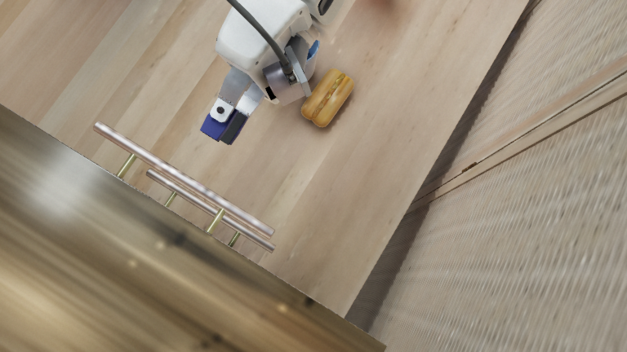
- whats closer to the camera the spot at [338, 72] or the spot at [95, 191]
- The spot at [95, 191].
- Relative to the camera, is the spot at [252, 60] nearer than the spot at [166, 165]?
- Yes.
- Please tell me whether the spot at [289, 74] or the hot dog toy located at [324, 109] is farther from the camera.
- The hot dog toy located at [324, 109].
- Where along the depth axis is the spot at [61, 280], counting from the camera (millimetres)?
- About 376mm.
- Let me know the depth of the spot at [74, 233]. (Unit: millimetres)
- About 382mm.
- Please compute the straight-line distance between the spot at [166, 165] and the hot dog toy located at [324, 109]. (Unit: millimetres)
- About 406mm.
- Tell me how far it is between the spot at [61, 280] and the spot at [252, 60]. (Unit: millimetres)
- About 211mm.
